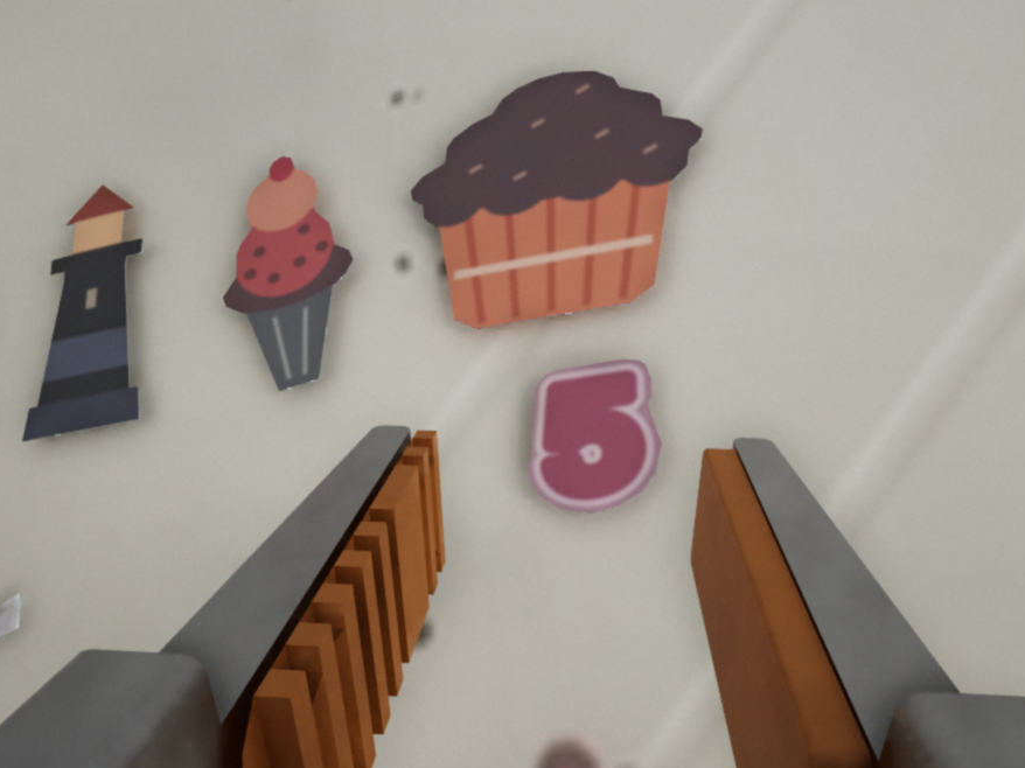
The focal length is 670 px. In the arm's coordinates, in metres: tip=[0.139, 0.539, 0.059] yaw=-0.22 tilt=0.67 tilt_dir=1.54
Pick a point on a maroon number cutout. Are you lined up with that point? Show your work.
Maroon number cutout: pixel (616, 439)
Where the gripper would land if it went straight down: (604, 534)
Error right in the image: about 0.002 m
Error up in the image: about 0.015 m
Image right, in the arm's axes = (cos(yaw), sin(yaw)) = (cos(-0.22), sin(-0.22)) = (0.976, -0.218)
Image up, in the arm's axes = (-sin(yaw), cos(yaw)) = (0.218, 0.976)
Move = error right * image right + error up * image up = 0.002 * (0.976, -0.218) + 0.015 * (0.218, 0.976) = (0.005, 0.014) m
New position = tip + move = (0.139, 0.539) + (0.005, 0.014) = (0.144, 0.553) m
Length of the move = sqrt(0.005^2 + 0.014^2) = 0.015 m
Lined up (within 0.02 m)? 0.015 < 0.02, so yes
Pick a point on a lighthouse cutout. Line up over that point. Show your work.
Lighthouse cutout: pixel (98, 383)
Where the gripper would land if it went straight down: (604, 534)
Error right in the image: about -0.097 m
Error up in the image: about 0.025 m
Image right, in the arm's axes = (cos(yaw), sin(yaw)) = (cos(-0.22), sin(-0.22)) = (0.976, -0.218)
Image up, in the arm's axes = (-sin(yaw), cos(yaw)) = (0.218, 0.976)
Move = error right * image right + error up * image up = -0.097 * (0.976, -0.218) + 0.025 * (0.218, 0.976) = (-0.089, 0.046) m
New position = tip + move = (0.139, 0.539) + (-0.089, 0.046) = (0.050, 0.585) m
Length of the move = sqrt((-0.089)^2 + 0.046^2) = 0.100 m
Lined up to begin with (within 0.02 m)? 0.100 >= 0.02, so no
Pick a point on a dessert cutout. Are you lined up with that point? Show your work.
Dessert cutout: pixel (290, 309)
Where the gripper would land if it went straight down: (604, 534)
Error right in the image: about -0.059 m
Error up in the image: about 0.039 m
Image right, in the arm's axes = (cos(yaw), sin(yaw)) = (cos(-0.22), sin(-0.22)) = (0.976, -0.218)
Image up, in the arm's axes = (-sin(yaw), cos(yaw)) = (0.218, 0.976)
Move = error right * image right + error up * image up = -0.059 * (0.976, -0.218) + 0.039 * (0.218, 0.976) = (-0.049, 0.051) m
New position = tip + move = (0.139, 0.539) + (-0.049, 0.051) = (0.090, 0.590) m
Length of the move = sqrt((-0.049)^2 + 0.051^2) = 0.071 m
Lined up (within 0.02 m)? 0.071 >= 0.02, so no
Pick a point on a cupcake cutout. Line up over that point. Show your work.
Cupcake cutout: pixel (583, 193)
Where the gripper would land if it went straight down: (604, 534)
Error right in the image: about -0.005 m
Error up in the image: about 0.059 m
Image right, in the arm's axes = (cos(yaw), sin(yaw)) = (cos(-0.22), sin(-0.22)) = (0.976, -0.218)
Image up, in the arm's axes = (-sin(yaw), cos(yaw)) = (0.218, 0.976)
Move = error right * image right + error up * image up = -0.005 * (0.976, -0.218) + 0.059 * (0.218, 0.976) = (0.008, 0.059) m
New position = tip + move = (0.139, 0.539) + (0.008, 0.059) = (0.147, 0.598) m
Length of the move = sqrt(0.008^2 + 0.059^2) = 0.060 m
Lined up to begin with (within 0.02 m)? 0.060 >= 0.02, so no
